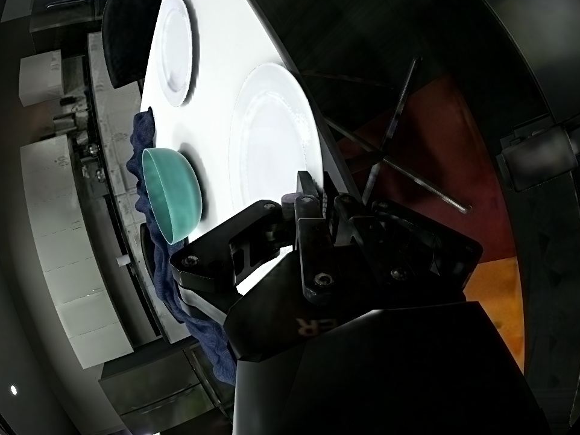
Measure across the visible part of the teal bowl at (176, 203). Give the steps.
Physical size ≈ 14.9 cm
Edge pixels: (161, 147), (186, 237)
Apparent size = sqrt((186 - 161)^2 + (237 - 147)^2) = 93 px
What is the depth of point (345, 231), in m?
0.113
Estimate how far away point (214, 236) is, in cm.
10.3
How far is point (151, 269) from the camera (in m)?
1.117
